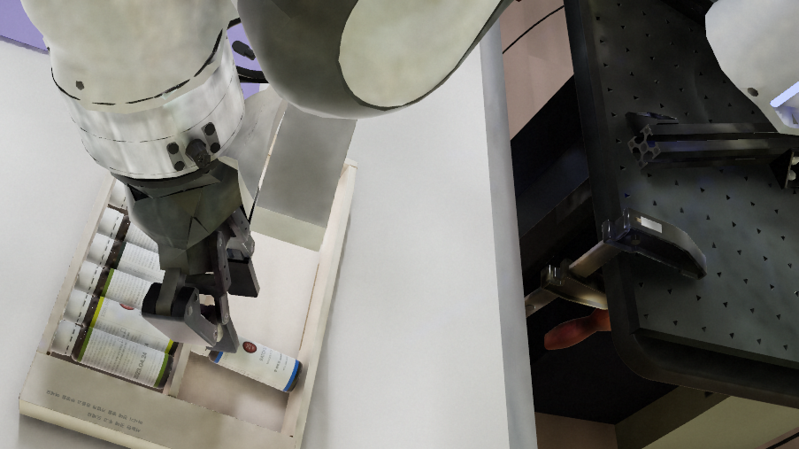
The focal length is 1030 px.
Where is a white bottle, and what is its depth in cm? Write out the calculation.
Pixel: (281, 369)
Opposite edges: (249, 377), (262, 345)
Apparent span = sqrt((262 - 249)^2 + (377 - 345)^2) = 35 px
Actual span: about 2.4 cm
Depth = focal length * actual span / apparent span = 1030 * 2.4 / 35 = 70.6 cm
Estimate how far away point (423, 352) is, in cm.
80.0
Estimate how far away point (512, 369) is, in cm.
82.9
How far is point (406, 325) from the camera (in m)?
0.806
